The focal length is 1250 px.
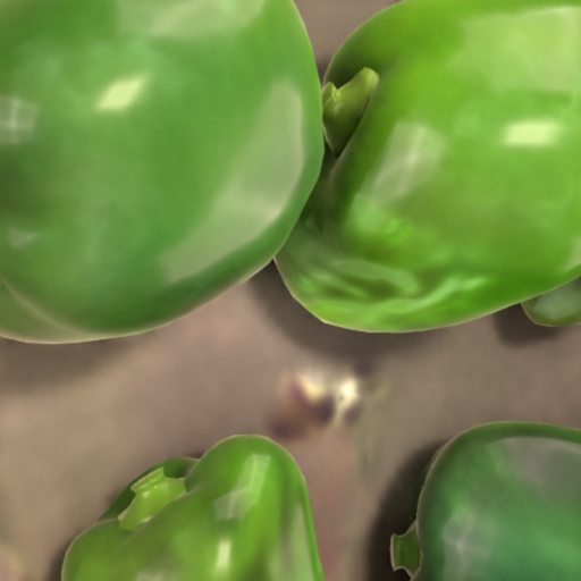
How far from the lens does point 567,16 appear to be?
34.7cm

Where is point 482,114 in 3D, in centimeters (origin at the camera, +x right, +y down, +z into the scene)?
(5.0, -4.6, 32.6)

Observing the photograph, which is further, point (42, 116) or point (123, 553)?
point (123, 553)

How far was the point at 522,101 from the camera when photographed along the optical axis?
328 millimetres

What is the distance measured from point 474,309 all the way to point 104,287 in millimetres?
119

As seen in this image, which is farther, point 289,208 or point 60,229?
point 289,208

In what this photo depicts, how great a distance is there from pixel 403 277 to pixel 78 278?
0.101 meters

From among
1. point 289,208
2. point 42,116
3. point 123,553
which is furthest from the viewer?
point 123,553

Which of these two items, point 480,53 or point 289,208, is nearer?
point 289,208

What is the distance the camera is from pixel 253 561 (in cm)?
32.8

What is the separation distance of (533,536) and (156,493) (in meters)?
0.111

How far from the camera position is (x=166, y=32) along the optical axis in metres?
0.279

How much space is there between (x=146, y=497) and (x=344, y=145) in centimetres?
11.3

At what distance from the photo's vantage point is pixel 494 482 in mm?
373

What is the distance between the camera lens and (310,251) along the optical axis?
0.358 m

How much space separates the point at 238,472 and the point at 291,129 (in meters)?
0.097

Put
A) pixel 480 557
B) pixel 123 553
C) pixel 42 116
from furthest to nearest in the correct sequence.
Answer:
1. pixel 480 557
2. pixel 123 553
3. pixel 42 116

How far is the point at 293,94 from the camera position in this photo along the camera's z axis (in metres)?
0.301

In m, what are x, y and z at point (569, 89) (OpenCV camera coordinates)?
(0.074, -0.054, 0.333)

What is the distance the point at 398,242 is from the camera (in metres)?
0.336

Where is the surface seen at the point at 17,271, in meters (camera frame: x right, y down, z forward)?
(-0.061, -0.004, 0.281)

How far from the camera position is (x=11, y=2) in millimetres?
290

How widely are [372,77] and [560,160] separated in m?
0.058
